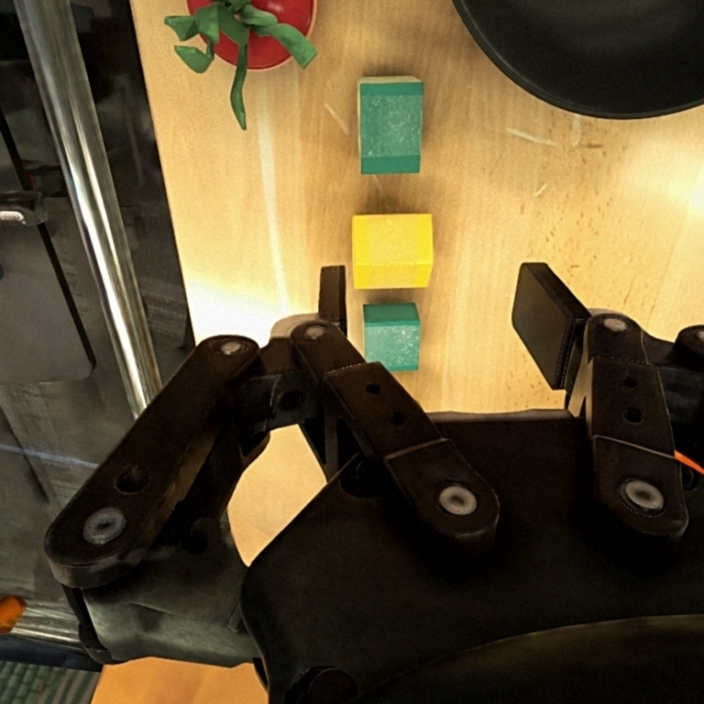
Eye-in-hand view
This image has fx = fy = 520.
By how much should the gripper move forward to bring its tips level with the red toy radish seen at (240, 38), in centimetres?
About 6.1 cm.
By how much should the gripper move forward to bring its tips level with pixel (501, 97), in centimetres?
About 13.4 cm.
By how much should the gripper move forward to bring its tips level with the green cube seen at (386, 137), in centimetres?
About 9.5 cm.
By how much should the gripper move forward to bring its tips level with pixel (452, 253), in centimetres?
About 13.2 cm.
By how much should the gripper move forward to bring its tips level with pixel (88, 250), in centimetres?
About 15.6 cm.
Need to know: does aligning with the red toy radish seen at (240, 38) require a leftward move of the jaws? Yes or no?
yes
